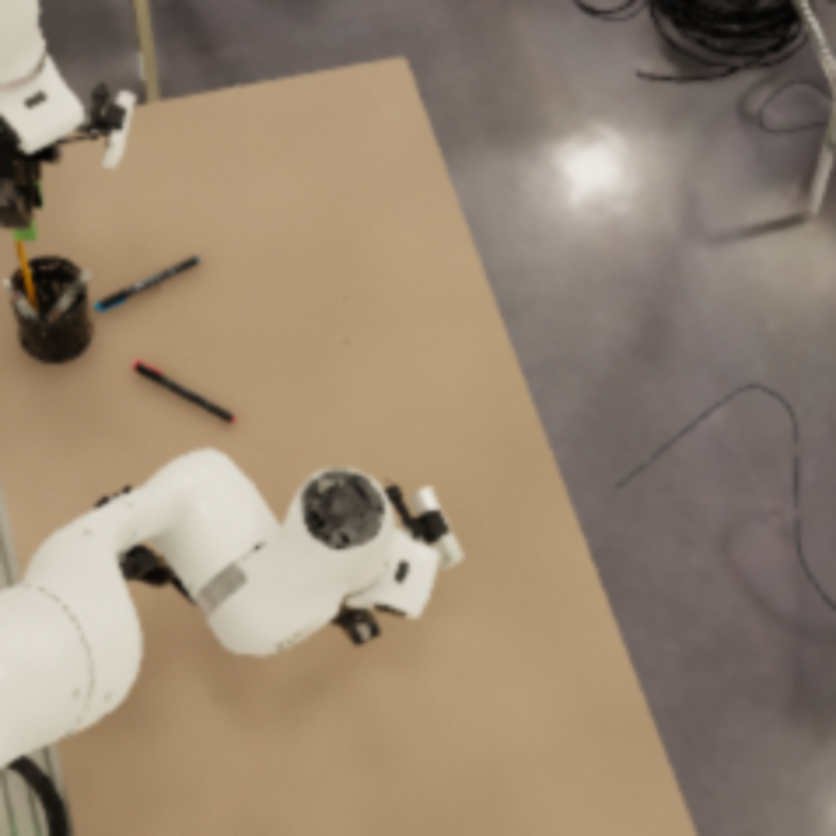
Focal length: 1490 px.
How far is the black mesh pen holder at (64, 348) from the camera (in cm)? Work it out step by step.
Physical size: about 12.1 cm
Edges: (42, 255), (60, 363)
Size in the image = sqrt((60 - 42)^2 + (363 - 255)^2) = 109 px
Depth = focal length * physical size / size in the image = 1490 * 12.1 / 109 = 165.4 cm
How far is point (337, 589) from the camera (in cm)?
121.9
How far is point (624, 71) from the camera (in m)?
3.024
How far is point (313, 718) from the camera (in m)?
1.521
